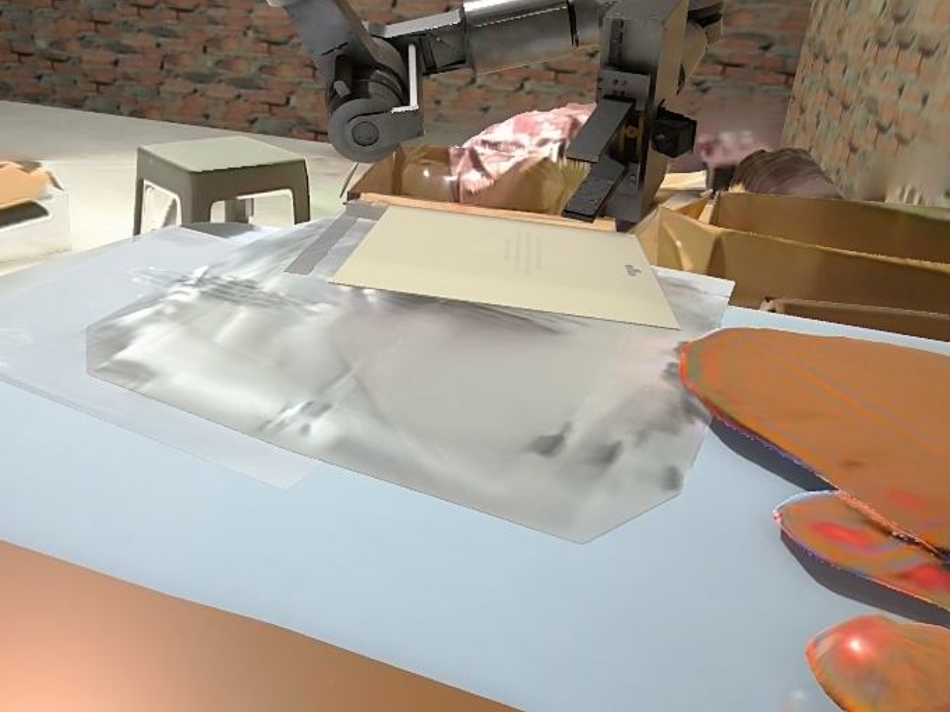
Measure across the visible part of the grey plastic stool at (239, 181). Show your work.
Actual size ≈ 39.2 cm
Edge pixels: (135, 189), (308, 177)
Size in the image = √((308 − 135)² + (189 − 177)²) = 173 px
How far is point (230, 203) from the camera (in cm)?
211.4
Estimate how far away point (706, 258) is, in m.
1.234
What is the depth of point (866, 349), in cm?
41.8
